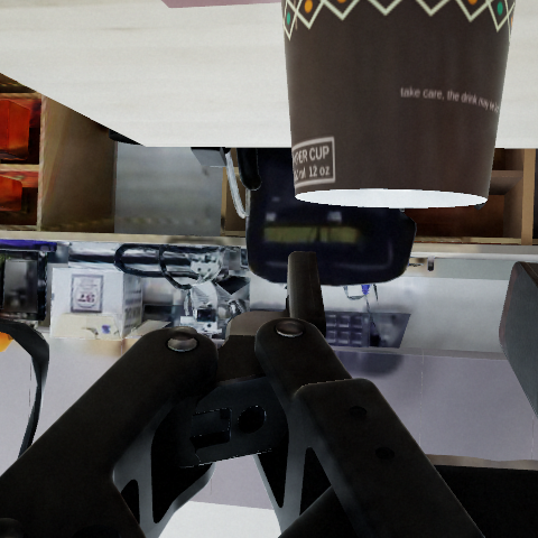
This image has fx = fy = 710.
Depth-wise, along the approach, pixel (373, 110) lies in front of the fingers by 48 mm.
To aim the arm at pixel (452, 92), jog it 17 mm right and 38 mm up.
To line the gripper up with pixel (373, 110) in its own frame, it must move 33 mm up.
